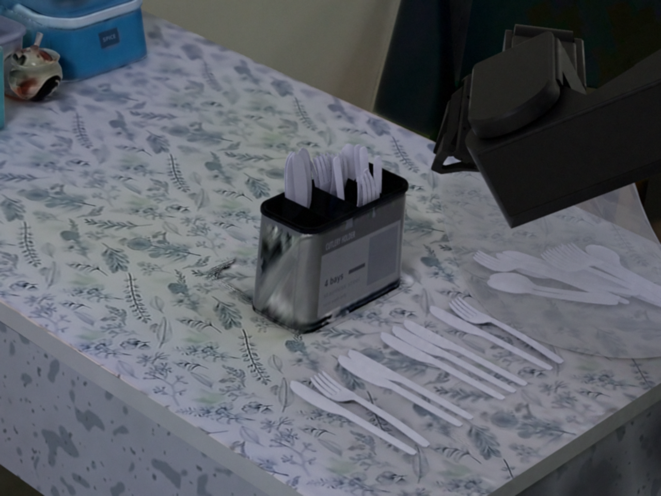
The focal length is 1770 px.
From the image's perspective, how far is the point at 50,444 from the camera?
6.492ft

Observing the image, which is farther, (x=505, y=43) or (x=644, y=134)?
(x=505, y=43)

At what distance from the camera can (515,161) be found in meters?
1.478

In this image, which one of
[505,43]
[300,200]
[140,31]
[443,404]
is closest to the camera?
[505,43]

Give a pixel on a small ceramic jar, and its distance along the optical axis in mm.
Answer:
(34, 74), 2400 mm

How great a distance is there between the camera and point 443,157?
1.892 meters

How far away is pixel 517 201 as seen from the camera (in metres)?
1.495

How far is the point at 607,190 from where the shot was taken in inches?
58.72

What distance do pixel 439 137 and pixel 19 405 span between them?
22.06 inches

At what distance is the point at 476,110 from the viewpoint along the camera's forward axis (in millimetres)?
1510

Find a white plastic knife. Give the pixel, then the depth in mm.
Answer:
[303,392], 1855 mm

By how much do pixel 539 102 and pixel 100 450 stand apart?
0.703m

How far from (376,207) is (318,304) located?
0.126m

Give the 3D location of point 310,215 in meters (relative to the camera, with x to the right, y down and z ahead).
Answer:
(-0.022, -0.036, 1.945)

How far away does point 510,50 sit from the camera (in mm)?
1604

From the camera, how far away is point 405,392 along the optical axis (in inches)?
73.63

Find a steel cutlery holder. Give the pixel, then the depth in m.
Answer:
[302,261], 1.916 m

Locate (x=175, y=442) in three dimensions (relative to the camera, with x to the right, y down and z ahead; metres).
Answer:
(-0.159, 0.200, 1.825)

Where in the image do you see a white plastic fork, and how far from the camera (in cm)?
(467, 315), 201.3 cm

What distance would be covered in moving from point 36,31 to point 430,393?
0.916 m
